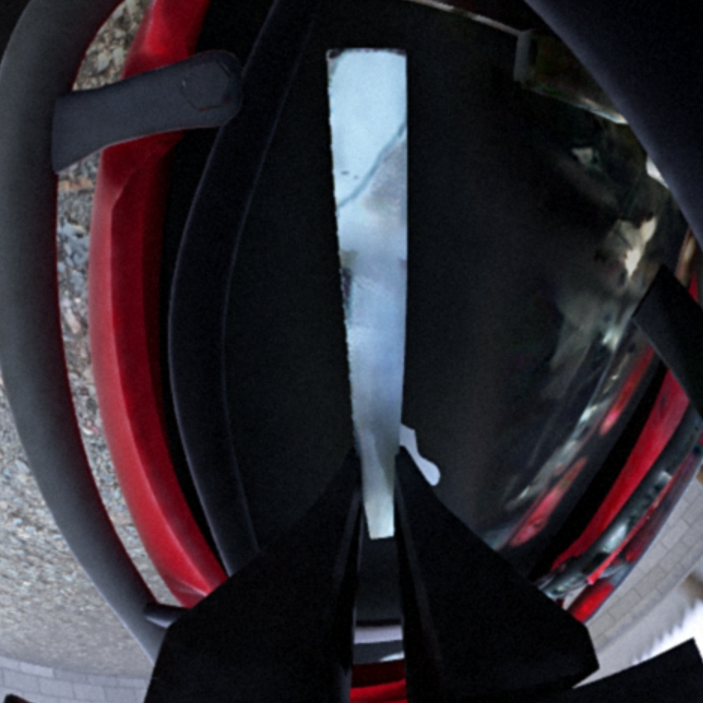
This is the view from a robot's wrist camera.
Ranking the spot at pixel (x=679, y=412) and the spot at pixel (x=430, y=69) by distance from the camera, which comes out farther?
The spot at pixel (x=679, y=412)

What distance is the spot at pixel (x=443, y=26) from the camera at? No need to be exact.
Approximately 7 centimeters

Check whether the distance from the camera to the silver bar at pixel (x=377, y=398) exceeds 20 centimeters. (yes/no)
No

